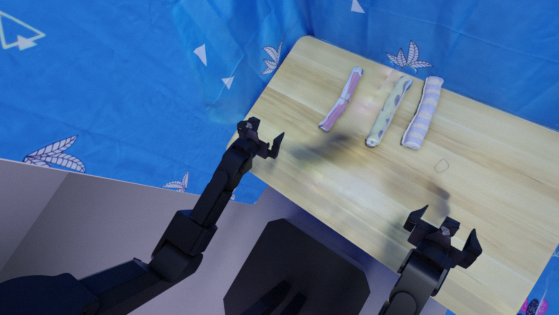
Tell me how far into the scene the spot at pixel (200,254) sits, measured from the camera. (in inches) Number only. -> 27.4
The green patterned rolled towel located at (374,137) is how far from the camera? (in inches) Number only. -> 32.5
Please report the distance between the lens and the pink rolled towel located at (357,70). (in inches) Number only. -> 35.5
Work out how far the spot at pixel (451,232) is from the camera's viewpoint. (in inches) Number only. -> 19.2
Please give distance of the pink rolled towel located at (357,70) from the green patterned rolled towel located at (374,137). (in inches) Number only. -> 10.2
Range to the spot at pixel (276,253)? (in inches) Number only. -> 53.1
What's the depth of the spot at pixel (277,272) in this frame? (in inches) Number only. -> 52.1
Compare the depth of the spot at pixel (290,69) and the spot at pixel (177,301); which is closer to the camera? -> spot at pixel (290,69)
